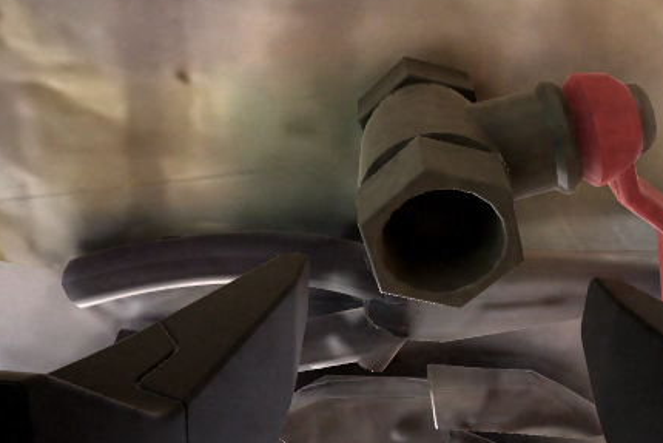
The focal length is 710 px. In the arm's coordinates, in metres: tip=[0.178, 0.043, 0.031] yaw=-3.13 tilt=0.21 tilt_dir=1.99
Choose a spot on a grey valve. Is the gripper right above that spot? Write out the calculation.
Grey valve: pixel (446, 206)
Spot straight below the gripper: (430, 219)
Error right in the image ≈ 0.002 m
Error up in the image ≈ 0.003 m
Image right, in the arm's axes = (cos(yaw), sin(yaw)) = (cos(-3.13), sin(-3.13)) = (-1.000, -0.012)
Image up, in the arm's axes = (-sin(yaw), cos(yaw)) = (0.012, -1.000)
Move = error right × image right + error up × image up = 0.002 × (-1.000, -0.012) + 0.003 × (0.012, -1.000) = (-0.002, -0.003) m
New position = tip + move = (0.178, 0.043) + (-0.002, -0.003) = (0.176, 0.040) m
Distance to move = √((-0.002)² + (-0.003)²) = 0.004 m
Lined up (within 0.02 m)? 0.004 < 0.02, so yes
